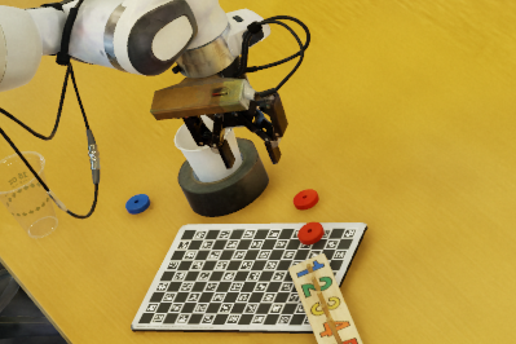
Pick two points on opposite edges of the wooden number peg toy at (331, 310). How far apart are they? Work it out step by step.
True size ≈ 5.4 cm
Edges: (309, 320), (346, 304)
Size in the image = √((346 - 309)² + (320 - 304)²) = 40 px
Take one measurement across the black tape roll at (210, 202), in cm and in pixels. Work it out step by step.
True size ≈ 11.9 cm
Edges: (186, 196), (262, 162)
Size in the image = √((262 - 186)² + (196 - 162)²) = 83 px
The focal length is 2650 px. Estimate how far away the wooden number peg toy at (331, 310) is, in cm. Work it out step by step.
Distance from the camera = focal length · true size / size in the image = 2650 · 5.4 / 40 = 357.8 cm
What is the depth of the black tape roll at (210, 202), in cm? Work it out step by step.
Distance from the camera = focal length · true size / size in the image = 2650 · 11.9 / 83 = 379.9 cm
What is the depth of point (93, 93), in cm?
417.8
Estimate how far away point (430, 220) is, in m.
3.628
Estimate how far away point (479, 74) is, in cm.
385.7
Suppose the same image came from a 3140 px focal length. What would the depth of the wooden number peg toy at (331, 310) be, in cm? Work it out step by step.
Distance from the camera = focal length · true size / size in the image = 3140 · 5.4 / 40 = 423.9 cm
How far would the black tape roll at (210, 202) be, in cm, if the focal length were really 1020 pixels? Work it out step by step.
Distance from the camera = focal length · true size / size in the image = 1020 · 11.9 / 83 = 146.2 cm
